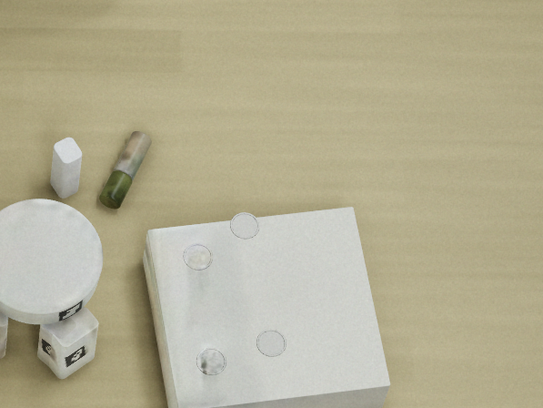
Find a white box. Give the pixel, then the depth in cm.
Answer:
(233, 289), 251.3 cm

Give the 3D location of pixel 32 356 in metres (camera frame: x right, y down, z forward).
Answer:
(-0.198, 0.126, 2.526)

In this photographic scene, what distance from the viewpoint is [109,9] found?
8.811 ft

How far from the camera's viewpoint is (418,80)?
8.814 feet

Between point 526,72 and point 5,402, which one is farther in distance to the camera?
point 526,72

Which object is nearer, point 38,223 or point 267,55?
point 38,223

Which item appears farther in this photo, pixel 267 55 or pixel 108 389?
pixel 267 55

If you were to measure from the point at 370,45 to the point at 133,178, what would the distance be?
25.7 cm

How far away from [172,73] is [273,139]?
0.108 m

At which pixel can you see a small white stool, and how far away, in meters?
[27, 280], 2.457 meters

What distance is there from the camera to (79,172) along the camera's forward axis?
8.429ft

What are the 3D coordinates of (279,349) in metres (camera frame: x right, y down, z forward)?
(0.007, 0.119, 2.492)

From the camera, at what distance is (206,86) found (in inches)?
104.76

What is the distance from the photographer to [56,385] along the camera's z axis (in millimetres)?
2517

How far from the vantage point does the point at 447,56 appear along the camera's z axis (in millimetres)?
2701

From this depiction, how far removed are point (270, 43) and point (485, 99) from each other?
195 mm

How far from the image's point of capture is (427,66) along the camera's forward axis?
2.694m

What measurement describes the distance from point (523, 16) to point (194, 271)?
0.422 metres

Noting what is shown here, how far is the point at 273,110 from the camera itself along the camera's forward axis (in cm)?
265.7

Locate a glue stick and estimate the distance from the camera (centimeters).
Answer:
(130, 157), 259.9 centimeters
